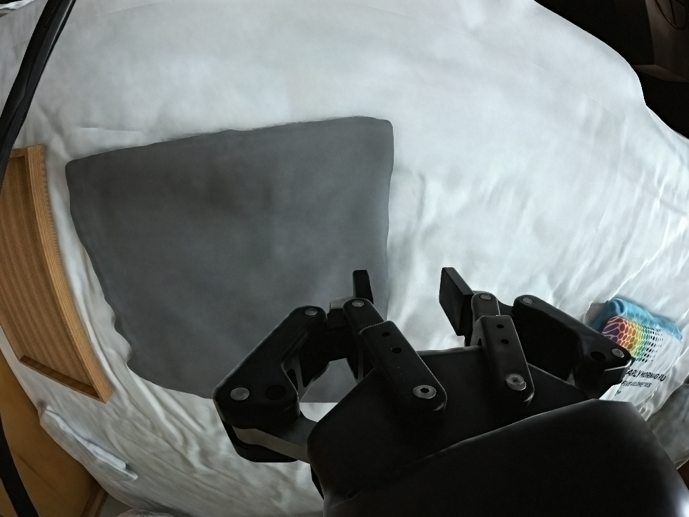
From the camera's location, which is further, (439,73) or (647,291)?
(647,291)

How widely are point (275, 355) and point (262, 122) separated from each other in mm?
182

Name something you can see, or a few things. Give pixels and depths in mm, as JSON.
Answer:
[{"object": "wooden tray wall", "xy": [39, 206], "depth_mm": 214}]

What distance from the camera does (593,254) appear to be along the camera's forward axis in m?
0.254

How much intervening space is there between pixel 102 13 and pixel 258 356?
0.328 metres

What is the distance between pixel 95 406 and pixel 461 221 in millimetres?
646

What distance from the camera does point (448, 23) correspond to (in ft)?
0.577

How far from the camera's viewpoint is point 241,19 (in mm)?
175

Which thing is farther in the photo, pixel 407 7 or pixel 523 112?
pixel 523 112

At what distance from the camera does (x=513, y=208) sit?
241 mm

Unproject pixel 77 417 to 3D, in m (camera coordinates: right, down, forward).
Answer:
(-0.570, 0.340, 0.425)

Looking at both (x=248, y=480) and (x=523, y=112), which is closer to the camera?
(x=523, y=112)

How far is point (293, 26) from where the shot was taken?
0.180 meters

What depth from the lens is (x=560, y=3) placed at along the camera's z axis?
0.591 meters

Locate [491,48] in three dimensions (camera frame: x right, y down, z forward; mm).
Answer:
(113, -162, 182)

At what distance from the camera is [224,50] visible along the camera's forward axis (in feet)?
0.608

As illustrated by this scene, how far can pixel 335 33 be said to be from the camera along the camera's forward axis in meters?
0.183

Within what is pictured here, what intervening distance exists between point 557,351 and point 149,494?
1.069 metres
